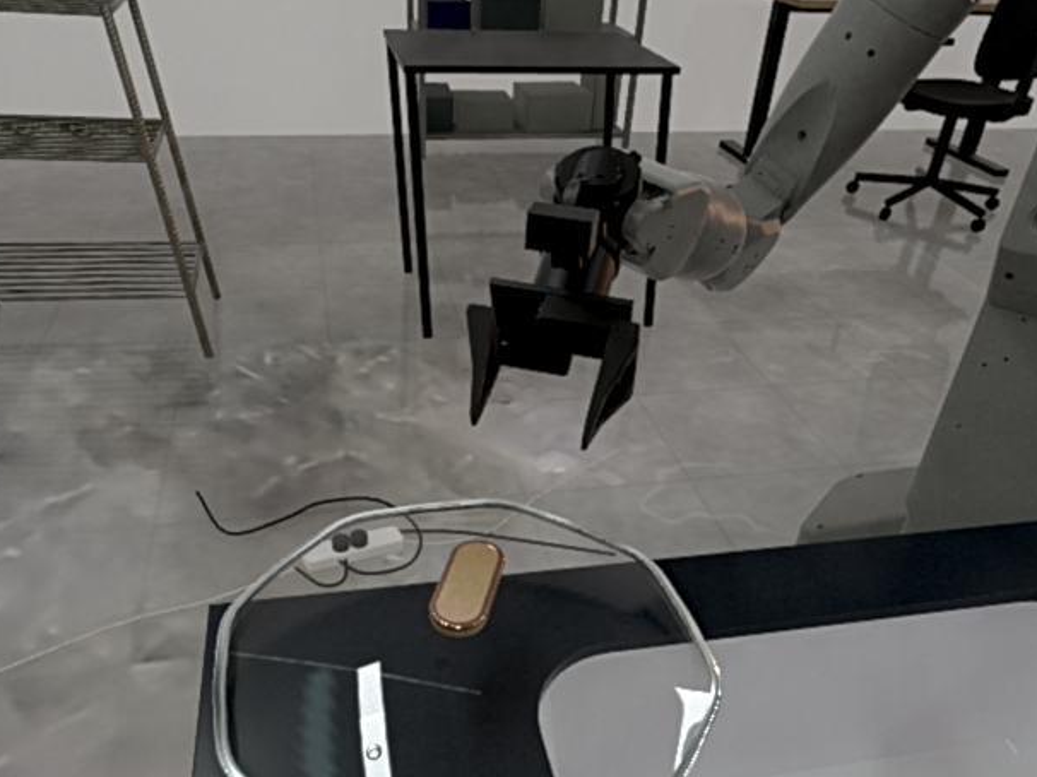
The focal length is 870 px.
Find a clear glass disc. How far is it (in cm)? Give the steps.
Pixel: (575, 673)
Edges: (215, 729), (713, 658)
Size in the image = √((713 − 215)² + (729 − 658)²) = 503 px
Physical size ≈ 30.1 cm
Distance from the camera = focal length × physical size ÷ size in the image = 870 × 30.1 ÷ 503 = 52.1 cm
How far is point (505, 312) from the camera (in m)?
0.634
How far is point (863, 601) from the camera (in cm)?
62.0
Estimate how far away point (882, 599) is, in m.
0.623
